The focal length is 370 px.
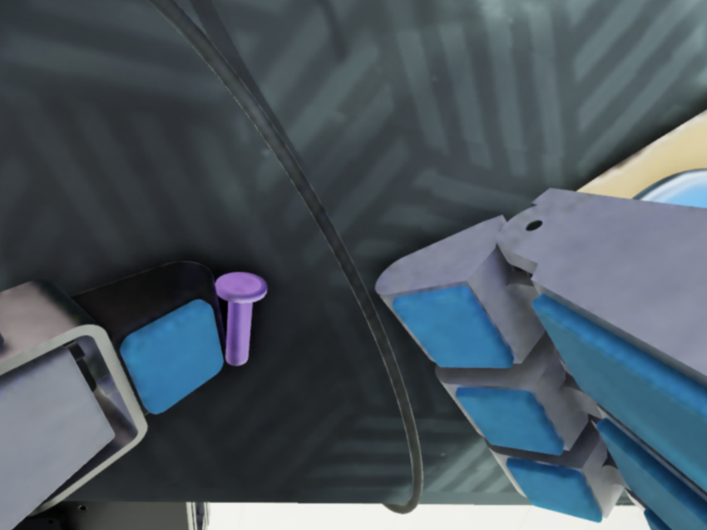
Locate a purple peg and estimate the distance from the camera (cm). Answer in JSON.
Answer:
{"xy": [237, 296], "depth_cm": 8.6}

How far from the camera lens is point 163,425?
11.0 centimetres

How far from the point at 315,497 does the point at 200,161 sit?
4.58 inches

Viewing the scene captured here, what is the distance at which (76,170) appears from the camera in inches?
3.31

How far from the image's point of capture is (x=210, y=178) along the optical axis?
89 mm

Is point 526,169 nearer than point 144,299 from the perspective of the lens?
No

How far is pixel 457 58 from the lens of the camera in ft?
0.29

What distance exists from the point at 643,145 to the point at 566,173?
2.3cm

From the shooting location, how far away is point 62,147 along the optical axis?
0.08m

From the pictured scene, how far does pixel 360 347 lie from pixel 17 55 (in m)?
0.10

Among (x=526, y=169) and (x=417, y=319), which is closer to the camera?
(x=417, y=319)

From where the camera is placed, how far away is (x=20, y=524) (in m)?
0.53

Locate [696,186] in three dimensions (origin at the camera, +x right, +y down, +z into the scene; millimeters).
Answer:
(88, -20, 94)

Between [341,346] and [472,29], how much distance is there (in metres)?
0.09

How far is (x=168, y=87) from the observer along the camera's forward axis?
81mm

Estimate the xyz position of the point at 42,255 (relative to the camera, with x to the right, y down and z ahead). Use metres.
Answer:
(-0.074, -0.002, 0.089)

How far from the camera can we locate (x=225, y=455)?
0.12 m
